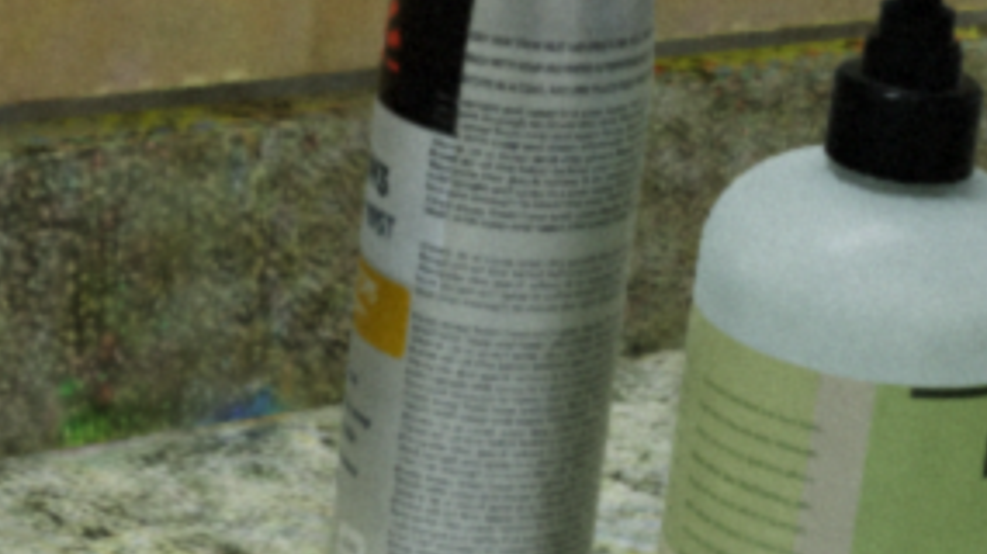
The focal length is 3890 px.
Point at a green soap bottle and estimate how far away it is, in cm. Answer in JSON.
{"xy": [822, 427], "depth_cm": 69.6}
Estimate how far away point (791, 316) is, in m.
0.692
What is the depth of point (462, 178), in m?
0.709
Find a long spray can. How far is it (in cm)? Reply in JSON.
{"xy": [445, 545], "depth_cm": 73.4}
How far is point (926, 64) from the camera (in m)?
0.696
